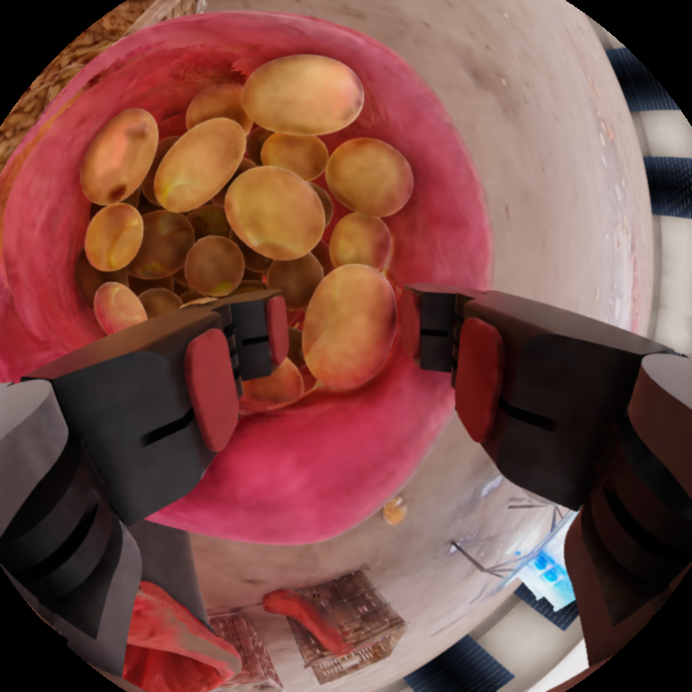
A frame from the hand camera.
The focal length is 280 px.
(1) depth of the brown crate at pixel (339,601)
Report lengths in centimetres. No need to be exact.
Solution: 66 centimetres
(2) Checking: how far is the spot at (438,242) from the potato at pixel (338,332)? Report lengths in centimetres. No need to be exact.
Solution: 10 centimetres
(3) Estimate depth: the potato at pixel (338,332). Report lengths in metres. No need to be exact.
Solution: 0.17 metres
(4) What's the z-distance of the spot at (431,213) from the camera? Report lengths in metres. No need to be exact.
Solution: 0.18 metres
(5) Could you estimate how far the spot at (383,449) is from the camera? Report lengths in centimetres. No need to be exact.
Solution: 14 centimetres
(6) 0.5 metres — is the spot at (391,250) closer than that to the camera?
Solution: yes
